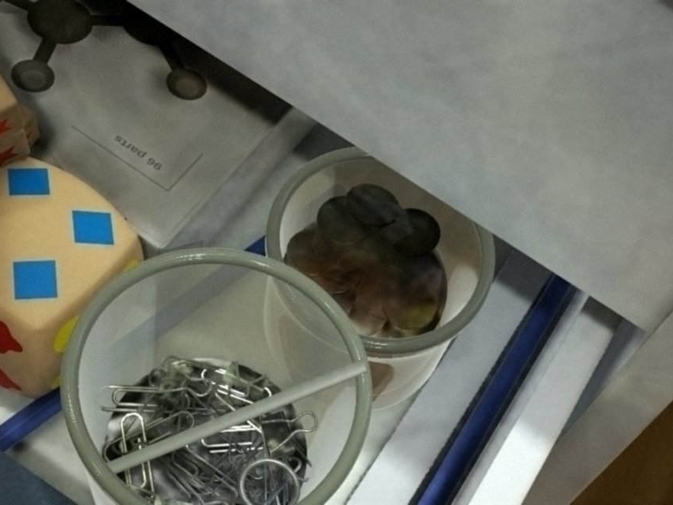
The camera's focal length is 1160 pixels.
est. distance the long blue strip at x=462, y=452 to the pale grey bar at x=262, y=408 (cm): 7.9
point x=178, y=488 distance from viewpoint (cm): 34.0
camera depth of point x=488, y=13 (cm): 27.0
the key ring at x=271, y=461 camera distance (cm): 34.8
